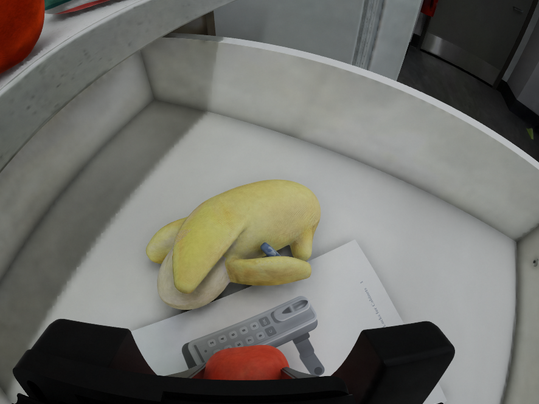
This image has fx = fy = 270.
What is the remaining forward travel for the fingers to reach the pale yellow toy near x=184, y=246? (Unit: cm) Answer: Roughly 2.5cm.
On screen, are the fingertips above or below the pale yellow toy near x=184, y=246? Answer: The fingertips appear below the pale yellow toy near x=184, y=246 in the frame.
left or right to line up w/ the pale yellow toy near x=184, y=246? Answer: Pretty sure it's left.
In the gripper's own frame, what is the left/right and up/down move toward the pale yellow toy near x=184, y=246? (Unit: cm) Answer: The gripper should go 2.8cm to the left and 6.9cm up.
